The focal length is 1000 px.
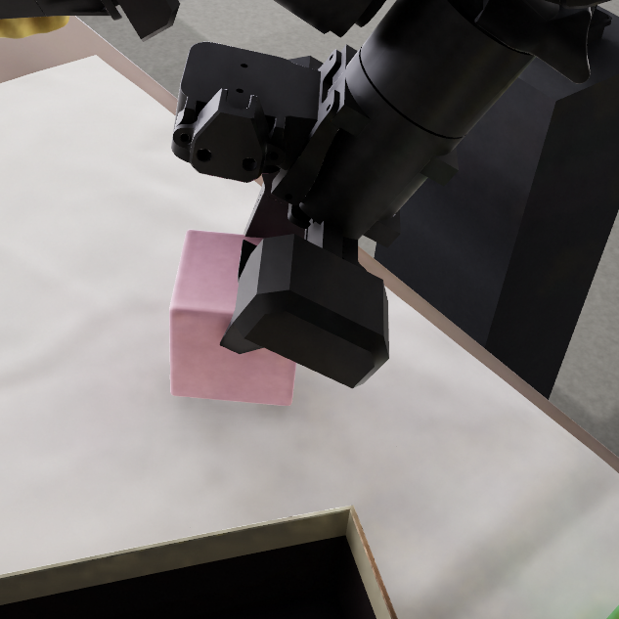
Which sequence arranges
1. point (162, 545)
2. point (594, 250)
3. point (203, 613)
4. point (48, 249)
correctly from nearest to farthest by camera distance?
point (162, 545) < point (203, 613) < point (48, 249) < point (594, 250)

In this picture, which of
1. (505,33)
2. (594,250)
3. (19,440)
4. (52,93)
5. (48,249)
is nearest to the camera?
(505,33)

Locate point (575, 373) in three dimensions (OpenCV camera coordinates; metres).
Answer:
(0.438, 0.105, 1.645)

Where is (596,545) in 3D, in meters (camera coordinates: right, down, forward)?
(0.142, 0.117, 0.498)

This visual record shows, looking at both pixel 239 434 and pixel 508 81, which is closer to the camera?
pixel 508 81

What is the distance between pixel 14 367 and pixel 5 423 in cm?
4.0

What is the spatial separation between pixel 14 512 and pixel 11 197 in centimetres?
24.9

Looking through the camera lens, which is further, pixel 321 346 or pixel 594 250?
pixel 594 250

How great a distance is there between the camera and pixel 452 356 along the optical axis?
585mm

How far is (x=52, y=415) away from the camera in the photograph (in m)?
0.529

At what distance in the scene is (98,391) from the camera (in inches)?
21.36

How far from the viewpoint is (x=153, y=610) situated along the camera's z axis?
43.2cm

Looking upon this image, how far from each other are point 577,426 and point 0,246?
36.1 centimetres

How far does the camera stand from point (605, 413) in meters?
1.586

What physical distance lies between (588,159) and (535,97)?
3.73 inches

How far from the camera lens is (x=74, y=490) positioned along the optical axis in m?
0.496

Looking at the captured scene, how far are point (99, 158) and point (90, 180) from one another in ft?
0.084

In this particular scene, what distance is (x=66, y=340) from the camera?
22.33 inches

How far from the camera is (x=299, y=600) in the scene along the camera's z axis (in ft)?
1.507

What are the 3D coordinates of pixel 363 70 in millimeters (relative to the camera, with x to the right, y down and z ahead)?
(22, -95, 397)

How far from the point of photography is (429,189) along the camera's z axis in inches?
31.85

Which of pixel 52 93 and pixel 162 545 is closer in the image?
pixel 162 545

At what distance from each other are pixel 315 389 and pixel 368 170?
0.180m
